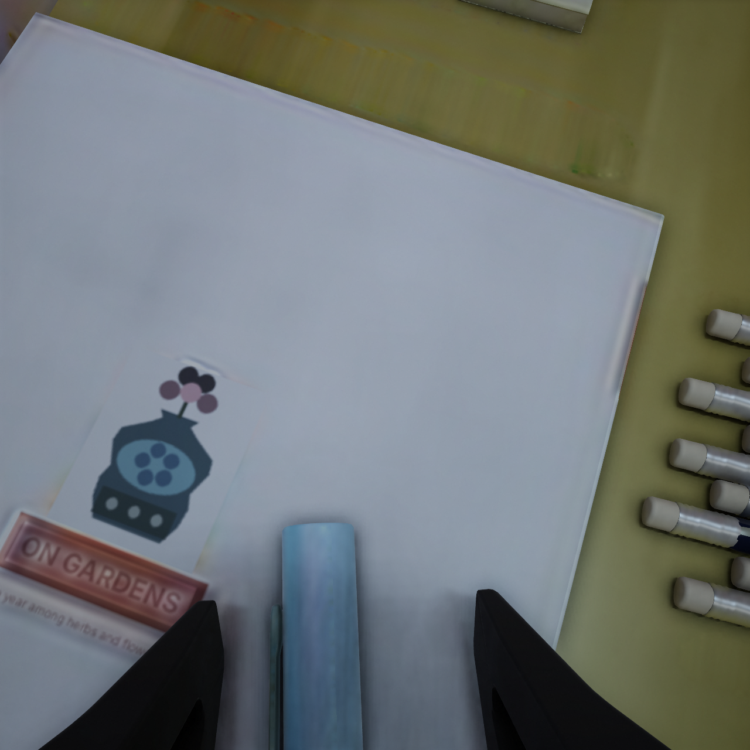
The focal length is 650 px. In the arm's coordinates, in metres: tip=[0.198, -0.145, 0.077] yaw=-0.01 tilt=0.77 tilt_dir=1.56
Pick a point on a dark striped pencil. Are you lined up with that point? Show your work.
Dark striped pencil: pixel (708, 527)
Going straight down, the gripper lands at: (348, 622)
Gap right in the image ≈ 0.078 m
Gap up in the image ≈ 0.016 m
Image right, in the arm's axes = (cos(yaw), sin(yaw)) = (cos(-0.01), sin(-0.01)) = (1.000, -0.010)
Image up, in the arm's axes = (-sin(yaw), cos(yaw)) = (0.010, 1.000)
Move = gap right × image right + gap up × image up = 0.078 × (1.000, -0.010) + 0.016 × (0.010, 1.000) = (0.078, 0.015) m
New position = tip + move = (0.198, -0.145) + (0.078, 0.015) = (0.276, -0.130) m
Length of the move = √(0.078² + 0.015²) = 0.079 m
Lined up (within 0.02 m)? 0.079 ≥ 0.02, so no
